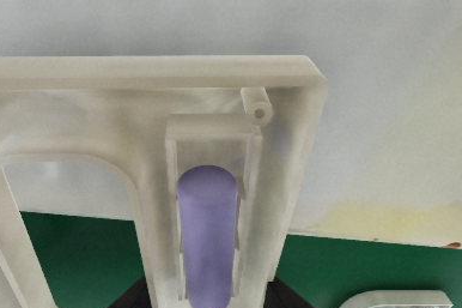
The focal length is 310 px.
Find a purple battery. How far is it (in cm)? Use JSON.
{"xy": [199, 204], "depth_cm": 6.8}
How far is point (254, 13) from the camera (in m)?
0.084
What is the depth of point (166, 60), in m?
0.059
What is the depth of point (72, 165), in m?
0.115
